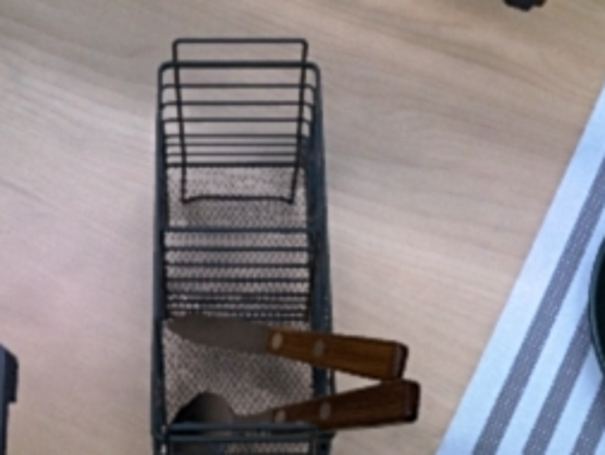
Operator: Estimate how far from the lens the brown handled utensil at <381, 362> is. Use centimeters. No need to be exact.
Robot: 69
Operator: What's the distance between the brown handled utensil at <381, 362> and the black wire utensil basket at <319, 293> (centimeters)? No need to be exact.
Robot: 11
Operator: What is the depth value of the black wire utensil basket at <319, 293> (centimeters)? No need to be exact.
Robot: 80
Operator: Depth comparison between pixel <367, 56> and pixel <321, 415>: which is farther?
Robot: pixel <367, 56>
